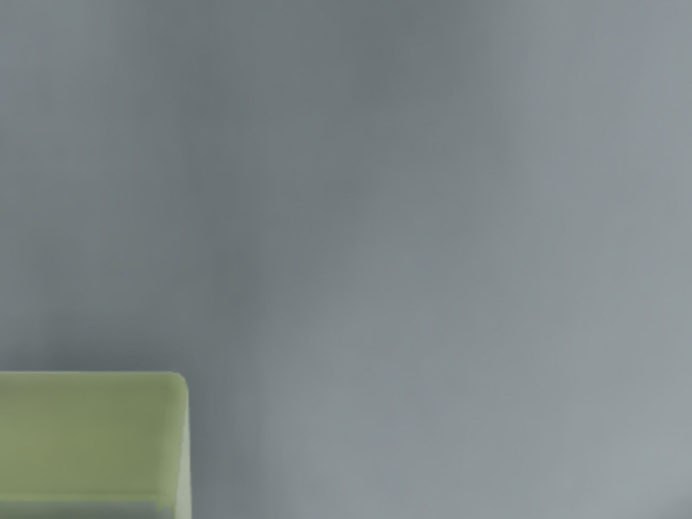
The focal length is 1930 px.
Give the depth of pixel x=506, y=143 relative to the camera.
~17.8 centimetres.
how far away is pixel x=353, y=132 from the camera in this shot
~17.7 centimetres.
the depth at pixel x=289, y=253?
~18.2 centimetres.
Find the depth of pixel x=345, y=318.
~18.5 centimetres.
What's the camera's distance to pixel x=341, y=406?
~18.9 centimetres.
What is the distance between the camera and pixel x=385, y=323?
~18.5 centimetres.
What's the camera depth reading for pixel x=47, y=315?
~18.4 centimetres.
